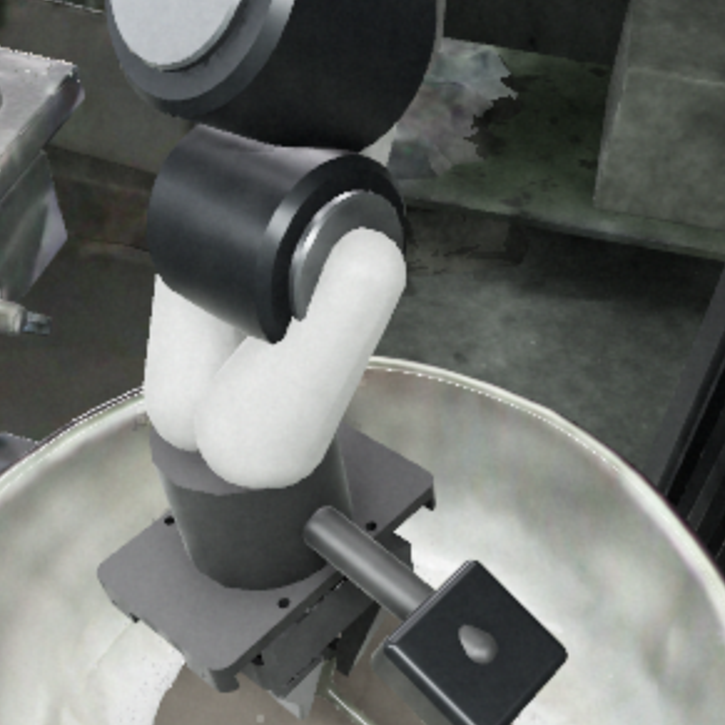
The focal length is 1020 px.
Input: please estimate depth for point x=360, y=494
1. 162.9 cm 2. 352.1 cm 3. 34.9 cm 4. 75.4 cm
Output: 3
Input: Is point x=601, y=215 nearer to the point the photo was taken from than point x=185, y=250?
1. Yes 2. No
Output: 2
Input: dist point x=185, y=250 to point x=115, y=556?
1. 7.0 cm 2. 32.2 cm 3. 19.4 cm 4. 11.7 cm
Output: 4
